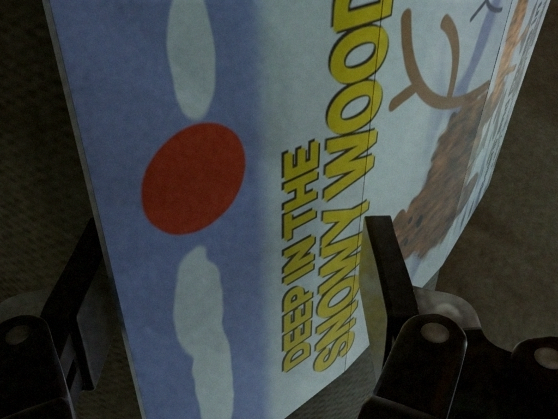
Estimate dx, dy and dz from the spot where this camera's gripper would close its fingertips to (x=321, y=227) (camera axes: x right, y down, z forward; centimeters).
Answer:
(2.1, -0.2, 0.9)

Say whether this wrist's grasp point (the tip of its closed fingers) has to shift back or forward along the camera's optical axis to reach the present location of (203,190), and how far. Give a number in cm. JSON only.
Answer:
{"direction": "back", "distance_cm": 2.6}

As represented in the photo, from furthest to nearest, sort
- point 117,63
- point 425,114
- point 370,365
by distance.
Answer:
point 370,365
point 425,114
point 117,63

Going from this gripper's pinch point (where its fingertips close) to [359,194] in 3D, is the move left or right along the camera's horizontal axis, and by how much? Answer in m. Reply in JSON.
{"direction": "right", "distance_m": 0.032}

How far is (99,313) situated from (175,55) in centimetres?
5.7

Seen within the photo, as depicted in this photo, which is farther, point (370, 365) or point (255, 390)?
point (370, 365)

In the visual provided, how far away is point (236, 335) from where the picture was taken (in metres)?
0.16

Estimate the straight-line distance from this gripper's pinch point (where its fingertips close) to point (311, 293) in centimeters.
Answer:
3.4

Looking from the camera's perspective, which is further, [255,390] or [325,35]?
[255,390]

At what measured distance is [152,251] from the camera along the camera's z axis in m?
0.13

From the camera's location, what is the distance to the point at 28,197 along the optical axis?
0.17 metres

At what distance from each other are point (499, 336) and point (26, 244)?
0.919 feet

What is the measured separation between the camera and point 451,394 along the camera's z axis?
0.10 meters

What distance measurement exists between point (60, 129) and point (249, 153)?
0.182ft

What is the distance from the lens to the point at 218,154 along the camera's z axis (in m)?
0.13

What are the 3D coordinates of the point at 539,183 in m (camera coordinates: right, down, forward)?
(0.191, -0.019, 0.433)

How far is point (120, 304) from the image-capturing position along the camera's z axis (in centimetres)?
12.7

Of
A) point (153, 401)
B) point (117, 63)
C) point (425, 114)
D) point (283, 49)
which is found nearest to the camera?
point (117, 63)

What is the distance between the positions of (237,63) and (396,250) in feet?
0.17

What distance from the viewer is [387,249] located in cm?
13.1

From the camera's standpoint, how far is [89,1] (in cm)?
9.4

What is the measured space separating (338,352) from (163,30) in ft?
0.45

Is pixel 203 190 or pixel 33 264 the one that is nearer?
pixel 203 190

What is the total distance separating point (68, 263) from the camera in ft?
0.42

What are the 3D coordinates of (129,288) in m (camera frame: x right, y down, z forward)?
(-0.032, 0.017, 0.127)

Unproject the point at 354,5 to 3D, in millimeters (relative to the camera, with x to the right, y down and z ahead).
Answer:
(17, -45, 132)

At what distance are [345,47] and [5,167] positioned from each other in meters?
0.10
